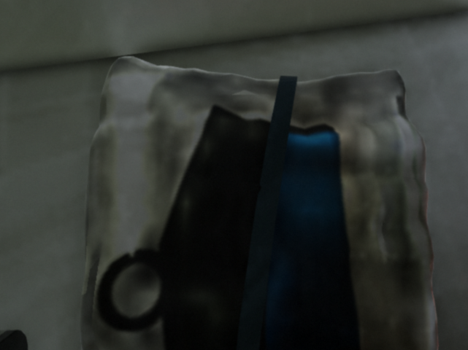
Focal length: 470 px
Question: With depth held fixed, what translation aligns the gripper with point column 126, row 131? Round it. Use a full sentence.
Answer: Pointing the fingers straight at point column 126, row 131 calls for a shift of 0.03 metres left and 0.05 metres up.

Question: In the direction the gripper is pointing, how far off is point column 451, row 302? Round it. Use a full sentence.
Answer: Along where the gripper points, the separation between its tips and point column 451, row 302 is 0.05 metres.

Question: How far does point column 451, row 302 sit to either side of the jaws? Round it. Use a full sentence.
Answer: The side-to-side move that centers the gripper on point column 451, row 302 is 0.07 metres right.

